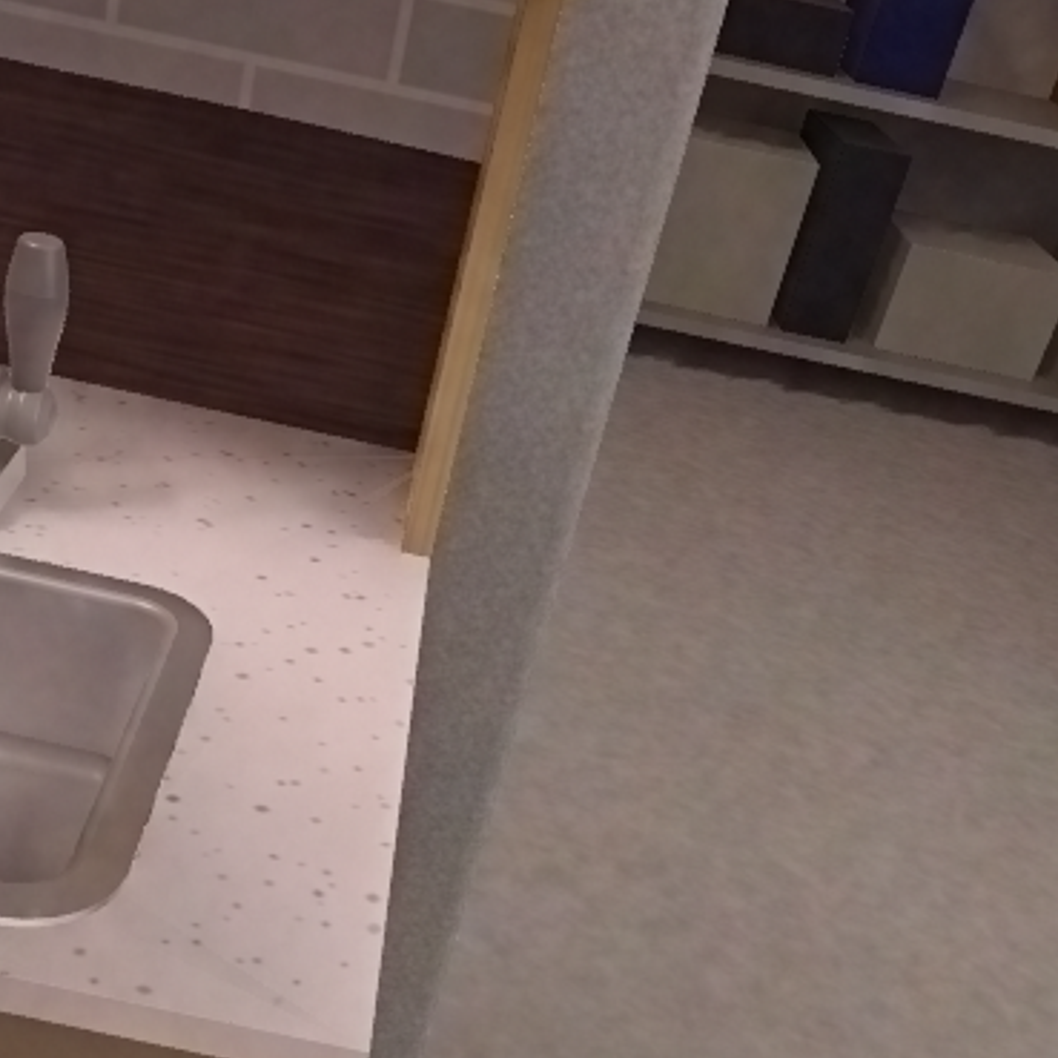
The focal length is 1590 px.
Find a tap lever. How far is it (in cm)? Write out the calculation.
Pixel: (44, 296)
Edge pixels: (37, 232), (37, 392)
Size in the image = 392 - 232 = 160 px
Real size ≈ 5.6 cm
Depth = focal length * real size / size in the image = 1590 * 5.6 / 160 = 55.6 cm
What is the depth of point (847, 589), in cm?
219.4
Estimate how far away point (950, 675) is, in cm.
202.3
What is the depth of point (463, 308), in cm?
57.0
